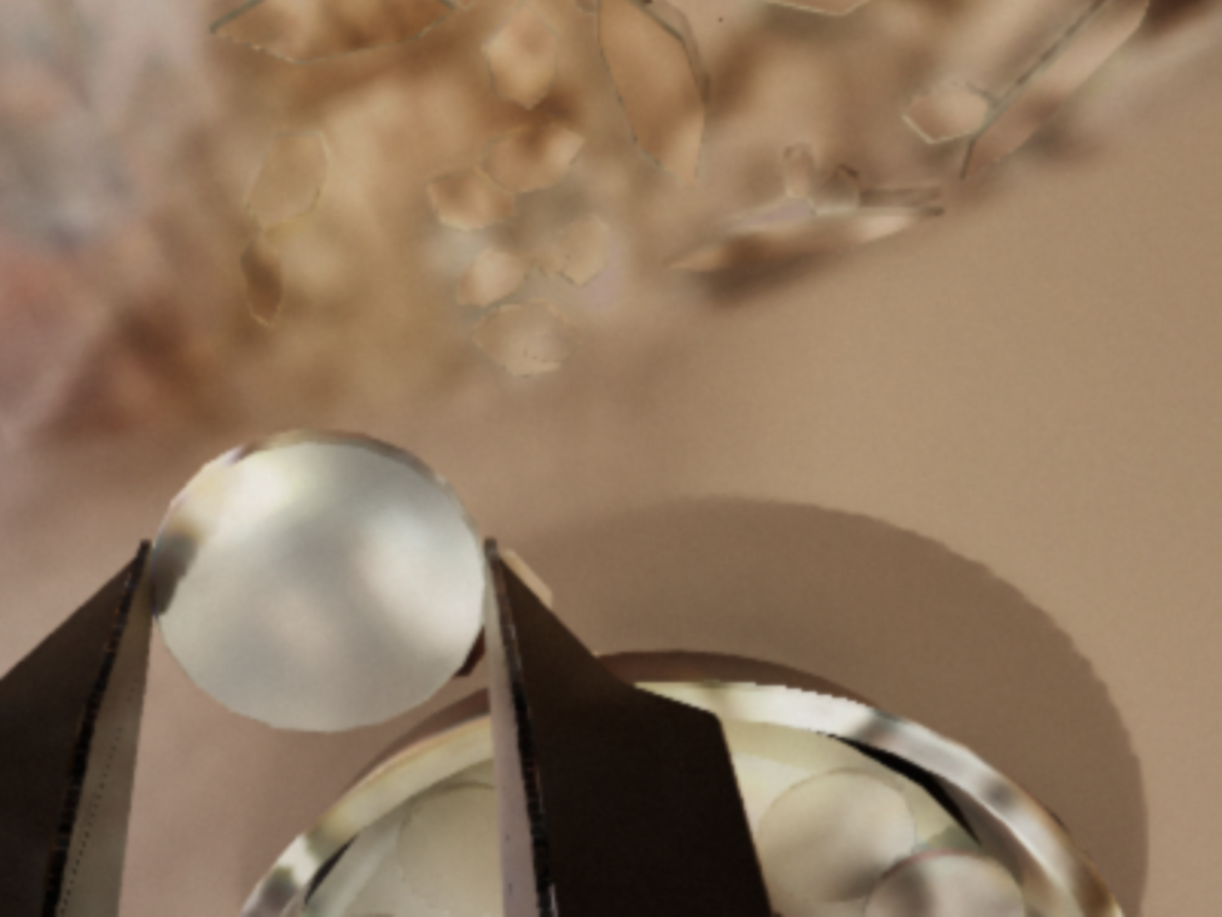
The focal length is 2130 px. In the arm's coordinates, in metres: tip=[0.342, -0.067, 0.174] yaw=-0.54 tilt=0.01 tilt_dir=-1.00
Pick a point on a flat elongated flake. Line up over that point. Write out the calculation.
Flat elongated flake: at (662, 62)
Spot straight below the gripper: (330, 35)
Gap right in the picture ≈ 0.046 m
Gap up in the picture ≈ -0.004 m
Picture right, in the arm's axes = (cos(yaw), sin(yaw)) = (cos(-0.54), sin(-0.54)) = (0.858, -0.514)
Picture up, in the arm's axes = (-sin(yaw), cos(yaw)) = (0.514, 0.858)
Move = gap right × picture right + gap up × picture up = 0.046 × (0.858, -0.514) + (-0.004) × (0.514, 0.858) = (0.037, -0.027) m
New position = tip + move = (0.342, -0.067) + (0.037, -0.027) = (0.379, -0.094) m
Distance to move = √(0.037² + (-0.027)²) = 0.046 m
Lined up already (within 0.02 m)? 0.046 ≥ 0.02, so no
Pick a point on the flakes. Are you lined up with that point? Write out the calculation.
Flakes: at (1025, 114)
Spot straight below the gripper: (330, 35)
Gap right in the picture ≈ 0.096 m
Gap up in the picture ≈ -0.012 m
Picture right, in the arm's axes = (cos(yaw), sin(yaw)) = (cos(-0.54), sin(-0.54)) = (0.858, -0.514)
Picture up, in the arm's axes = (-sin(yaw), cos(yaw)) = (0.514, 0.858)
Move = gap right × picture right + gap up × picture up = 0.096 × (0.858, -0.514) + (-0.012) × (0.514, 0.858) = (0.076, -0.060) m
New position = tip + move = (0.342, -0.067) + (0.076, -0.060) = (0.418, -0.127) m
Distance to move = √(0.076² + (-0.060)²) = 0.097 m
Lined up (within 0.02 m)? 0.097 ≥ 0.02, so no
